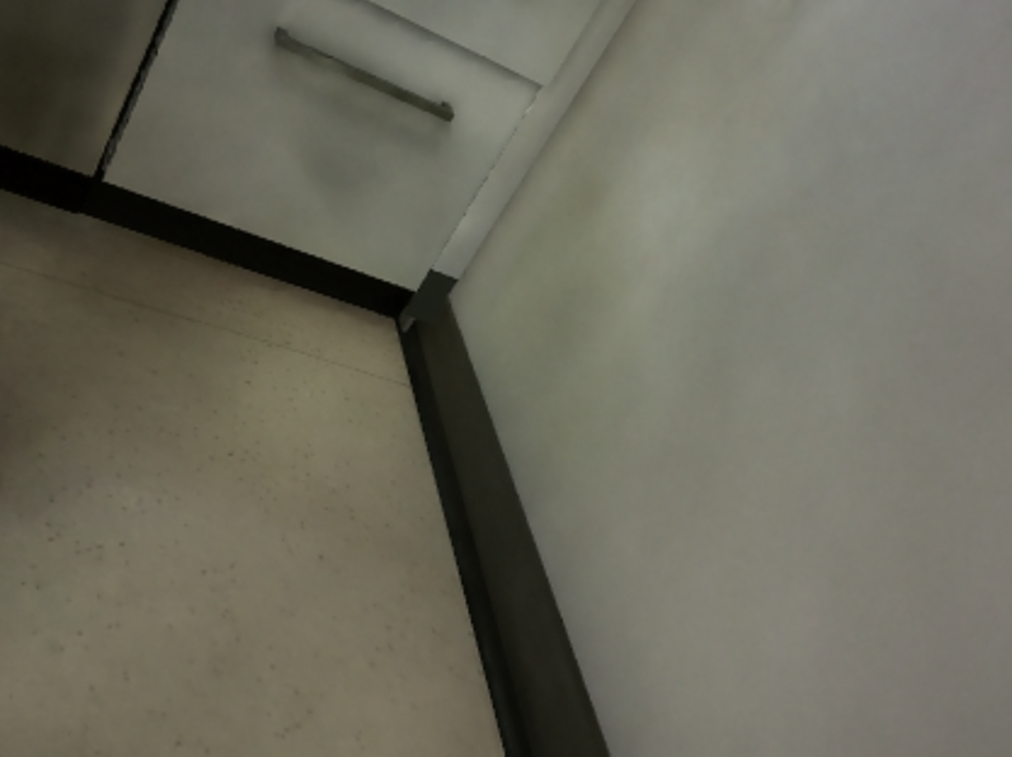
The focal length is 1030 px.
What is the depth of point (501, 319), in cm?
132.2
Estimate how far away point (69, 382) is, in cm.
110.7
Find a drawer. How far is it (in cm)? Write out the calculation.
Position in the image: (302, 132)
Edge pixels: (155, 51), (470, 204)
Size in the image = √((470 − 155)² + (204 − 51)²) = 350 px
Physical size ≈ 44.2 cm
Depth = focal length × physical size ÷ size in the image = 1030 × 44.2 ÷ 350 = 130.1 cm
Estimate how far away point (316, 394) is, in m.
1.323
